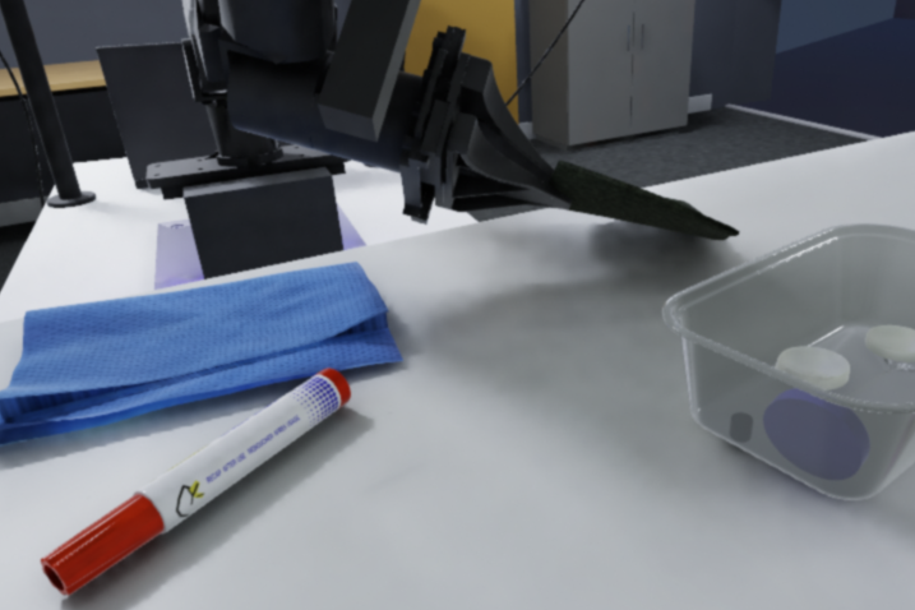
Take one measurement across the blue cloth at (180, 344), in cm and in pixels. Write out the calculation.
Actual size ~ 19.2 cm
Edge pixels: (11, 379), (385, 303)
Size in pixels = sqrt((385 - 11)**2 + (379 - 303)**2) = 382 px
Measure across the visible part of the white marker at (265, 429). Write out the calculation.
Actual size ~ 9.7 cm
Edge pixels: (155, 508), (342, 375)
Size in pixels = sqrt((342 - 155)**2 + (508 - 375)**2) = 229 px
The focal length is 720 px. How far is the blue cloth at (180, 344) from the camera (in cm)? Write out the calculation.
Distance = focal length * actual size / size in pixels = 720 * 19.2 / 382 = 36.2 cm
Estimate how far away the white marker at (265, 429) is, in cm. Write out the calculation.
Distance = focal length * actual size / size in pixels = 720 * 9.7 / 229 = 30.5 cm
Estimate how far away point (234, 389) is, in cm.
35.1
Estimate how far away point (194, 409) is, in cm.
34.8
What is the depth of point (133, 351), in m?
0.387
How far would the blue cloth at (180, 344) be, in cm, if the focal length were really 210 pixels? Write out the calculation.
Distance = focal length * actual size / size in pixels = 210 * 19.2 / 382 = 10.6 cm
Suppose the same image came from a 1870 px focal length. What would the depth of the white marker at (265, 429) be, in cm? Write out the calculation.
Distance = focal length * actual size / size in pixels = 1870 * 9.7 / 229 = 79.2 cm
